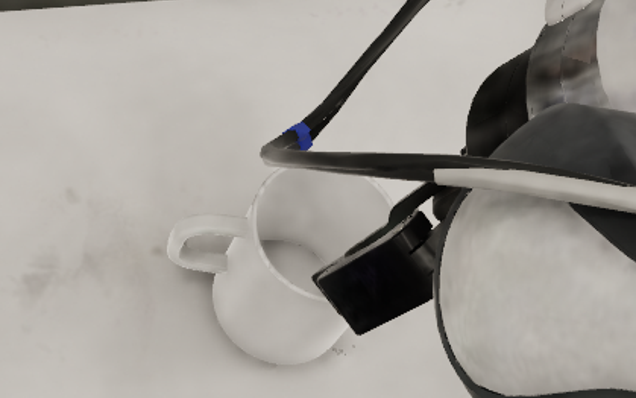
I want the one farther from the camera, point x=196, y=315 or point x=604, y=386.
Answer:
Point x=196, y=315.
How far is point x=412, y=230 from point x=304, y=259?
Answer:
0.251 meters.
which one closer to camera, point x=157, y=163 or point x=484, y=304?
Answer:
Point x=484, y=304.
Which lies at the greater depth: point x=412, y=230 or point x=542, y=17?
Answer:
Point x=542, y=17.
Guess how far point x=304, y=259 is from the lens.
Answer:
1.058 meters.
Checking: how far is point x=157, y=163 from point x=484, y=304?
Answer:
0.463 meters.
